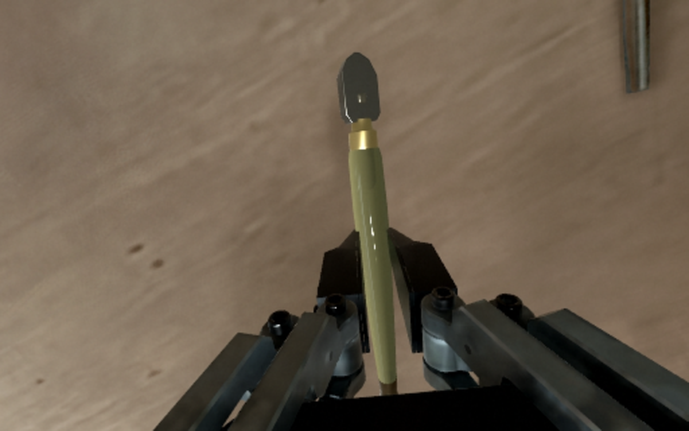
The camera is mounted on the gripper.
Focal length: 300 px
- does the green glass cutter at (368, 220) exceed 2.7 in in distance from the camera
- Yes
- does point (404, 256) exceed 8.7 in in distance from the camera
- No
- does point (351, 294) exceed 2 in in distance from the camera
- Yes
